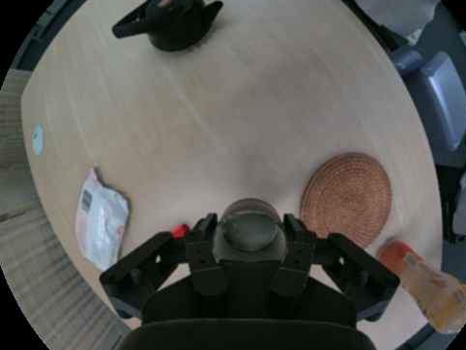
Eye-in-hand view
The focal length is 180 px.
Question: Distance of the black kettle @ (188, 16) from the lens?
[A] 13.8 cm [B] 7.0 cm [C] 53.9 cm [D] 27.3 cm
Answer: A

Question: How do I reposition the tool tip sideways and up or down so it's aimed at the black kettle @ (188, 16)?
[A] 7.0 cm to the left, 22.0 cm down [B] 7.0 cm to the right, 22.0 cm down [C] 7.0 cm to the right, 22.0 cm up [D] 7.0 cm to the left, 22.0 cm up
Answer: D

